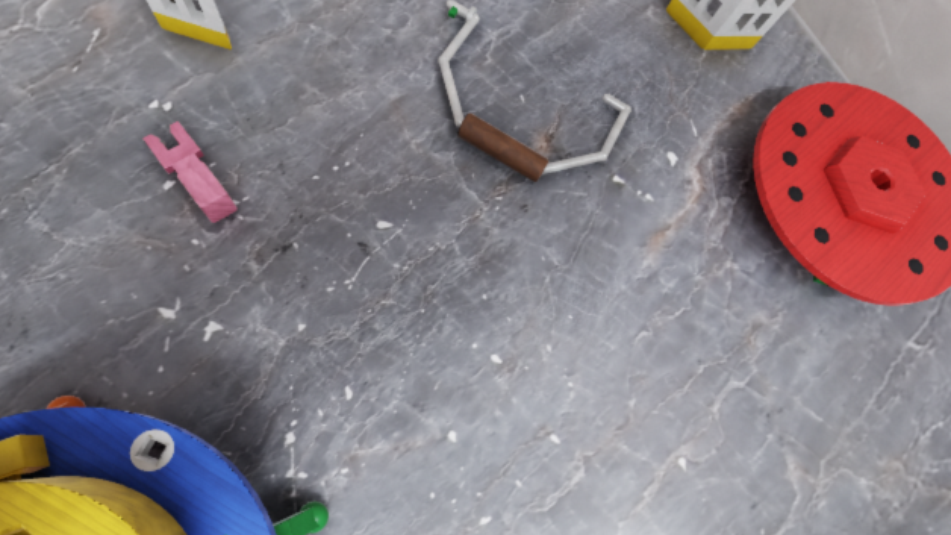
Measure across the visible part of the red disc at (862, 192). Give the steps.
Actual span ≈ 16.3 cm
Edges: (784, 97), (943, 291)
Span in the image = √((943 − 784)² + (291 − 97)²) = 251 px
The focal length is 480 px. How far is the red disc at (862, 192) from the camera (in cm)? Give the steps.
Depth = focal length × actual span / span in the image = 480 × 16.3 / 251 = 31.2 cm
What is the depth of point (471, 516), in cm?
26.1
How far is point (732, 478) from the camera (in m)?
0.291
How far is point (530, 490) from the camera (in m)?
0.270
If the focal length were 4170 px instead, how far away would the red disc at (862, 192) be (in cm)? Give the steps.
Depth = focal length × actual span / span in the image = 4170 × 16.3 / 251 = 270.8 cm
